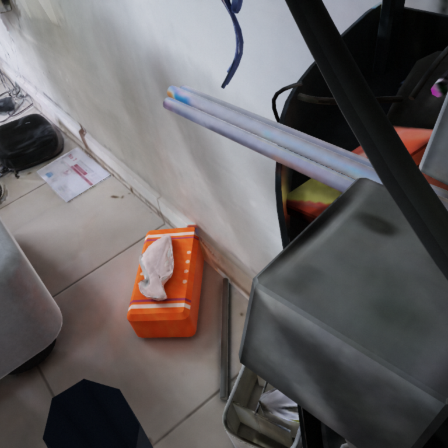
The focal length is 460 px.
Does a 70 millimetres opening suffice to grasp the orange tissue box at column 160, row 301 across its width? No.
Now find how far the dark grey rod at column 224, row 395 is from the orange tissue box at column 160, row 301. About 196 millimetres.
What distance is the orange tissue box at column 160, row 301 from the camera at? About 847 millimetres.
